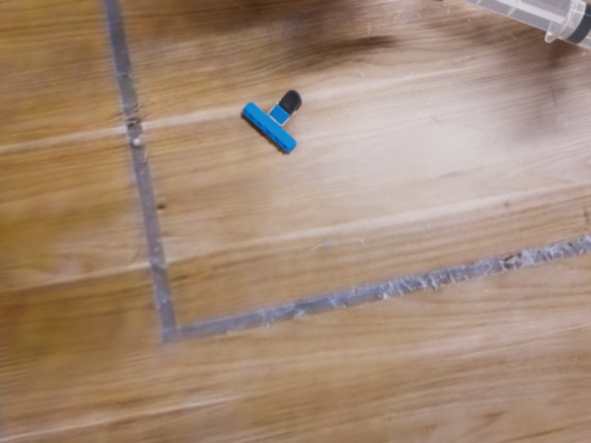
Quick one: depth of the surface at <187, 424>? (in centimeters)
66.6 centimeters

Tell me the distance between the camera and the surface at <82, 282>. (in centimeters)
67.7 centimeters

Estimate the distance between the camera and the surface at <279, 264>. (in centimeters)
69.8 centimeters

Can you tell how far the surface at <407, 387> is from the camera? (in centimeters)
69.2 centimeters

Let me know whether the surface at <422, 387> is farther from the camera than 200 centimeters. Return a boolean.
false

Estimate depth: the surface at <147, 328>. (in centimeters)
67.6 centimeters

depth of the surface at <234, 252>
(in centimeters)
69.5 centimeters

